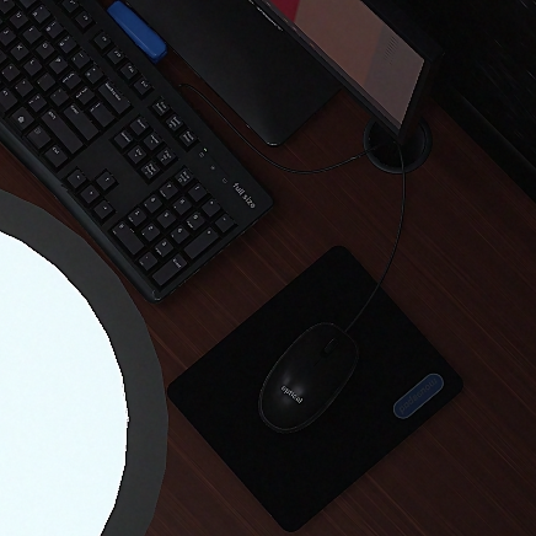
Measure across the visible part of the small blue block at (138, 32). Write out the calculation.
True size ≈ 6.9 cm
Edges: (111, 5), (163, 57)
Size in the image = sqrt((163 - 111)^2 + (57 - 5)^2) = 74 px
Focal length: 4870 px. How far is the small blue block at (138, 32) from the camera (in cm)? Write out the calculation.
Depth = focal length * true size / size in the image = 4870 * 6.9 / 74 = 454.1 cm
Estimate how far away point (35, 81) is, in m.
4.51
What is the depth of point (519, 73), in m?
4.43
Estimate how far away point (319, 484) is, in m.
4.44
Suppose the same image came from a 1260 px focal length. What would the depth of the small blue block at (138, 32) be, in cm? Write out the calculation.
Depth = focal length * true size / size in the image = 1260 * 6.9 / 74 = 117.5 cm
